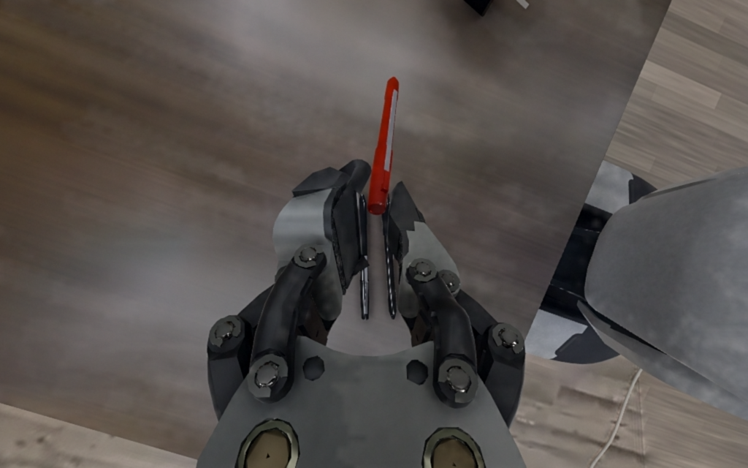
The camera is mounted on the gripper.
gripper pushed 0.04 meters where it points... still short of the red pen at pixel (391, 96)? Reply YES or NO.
YES
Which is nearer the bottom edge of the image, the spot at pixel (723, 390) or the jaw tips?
The spot at pixel (723, 390)
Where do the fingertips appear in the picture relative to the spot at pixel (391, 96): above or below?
Below
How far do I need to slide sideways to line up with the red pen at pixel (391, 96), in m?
Right 0.007 meters
